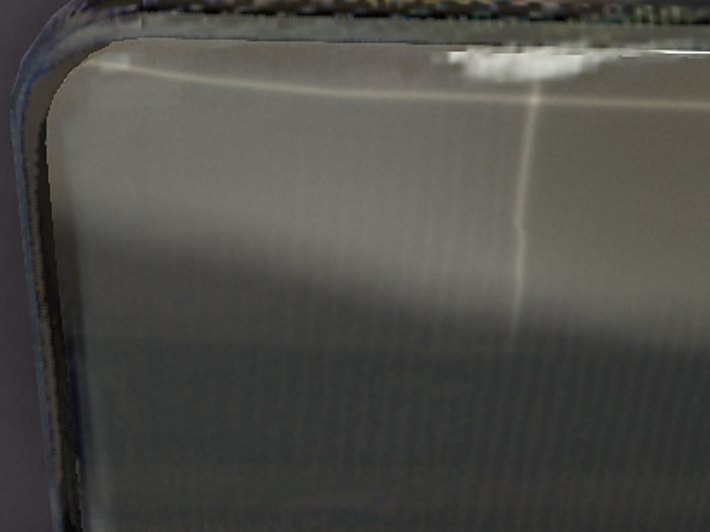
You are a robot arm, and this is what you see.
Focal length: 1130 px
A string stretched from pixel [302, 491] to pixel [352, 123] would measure 3 cm.
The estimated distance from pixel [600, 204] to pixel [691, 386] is 2 cm.
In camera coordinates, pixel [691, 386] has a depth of 9 cm.
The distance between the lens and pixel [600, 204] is 9 cm.
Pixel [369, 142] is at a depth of 8 cm.
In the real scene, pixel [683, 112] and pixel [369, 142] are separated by 2 cm, point to point.
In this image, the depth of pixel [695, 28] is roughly 8 cm.
